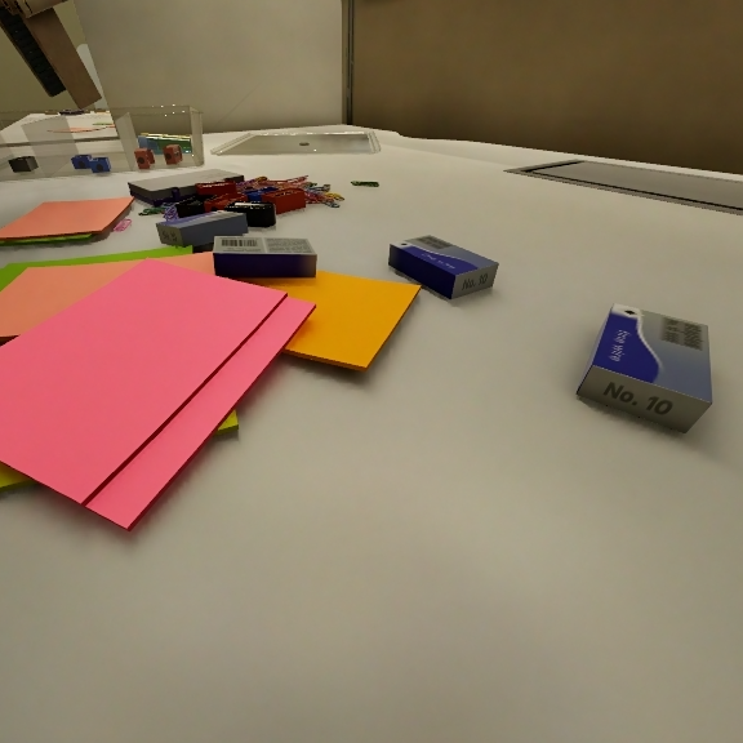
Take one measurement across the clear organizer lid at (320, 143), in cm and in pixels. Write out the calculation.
True size ≈ 26.5 cm
Opposite edges: (227, 143), (379, 143)
Size in pixels = 379 - 227 = 152 px
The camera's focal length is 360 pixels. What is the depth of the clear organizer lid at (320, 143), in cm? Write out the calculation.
Distance from the camera = focal length × true size / size in pixels = 360 × 26.5 / 152 = 62.8 cm
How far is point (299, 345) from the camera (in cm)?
13.6
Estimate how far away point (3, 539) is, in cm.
8.5
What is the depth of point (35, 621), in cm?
7.2
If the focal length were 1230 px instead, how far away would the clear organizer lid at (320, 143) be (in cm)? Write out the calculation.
Distance from the camera = focal length × true size / size in pixels = 1230 × 26.5 / 152 = 214.4 cm
